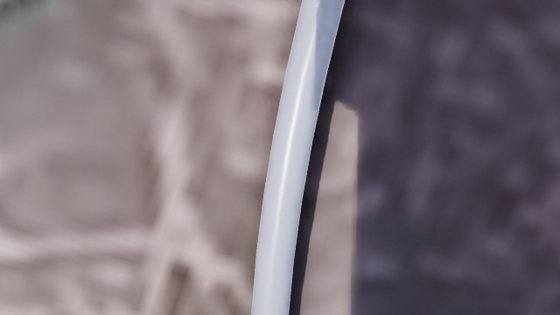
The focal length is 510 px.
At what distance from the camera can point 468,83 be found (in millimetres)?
86

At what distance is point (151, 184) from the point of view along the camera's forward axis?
3.32 inches

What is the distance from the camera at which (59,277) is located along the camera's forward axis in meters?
0.083

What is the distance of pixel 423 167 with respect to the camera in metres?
0.089

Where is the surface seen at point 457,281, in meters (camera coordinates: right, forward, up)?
(0.033, 0.093, -0.023)

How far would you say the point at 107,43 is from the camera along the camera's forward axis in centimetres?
8.0

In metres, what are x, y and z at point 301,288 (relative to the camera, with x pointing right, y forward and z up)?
(0.004, 0.089, -0.023)

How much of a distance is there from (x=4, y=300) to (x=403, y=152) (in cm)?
7.2

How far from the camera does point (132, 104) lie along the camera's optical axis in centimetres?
8.3

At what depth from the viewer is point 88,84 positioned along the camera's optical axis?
80 millimetres

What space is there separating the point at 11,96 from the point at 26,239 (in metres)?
0.023

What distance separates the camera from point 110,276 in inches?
3.30

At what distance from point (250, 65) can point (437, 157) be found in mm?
36
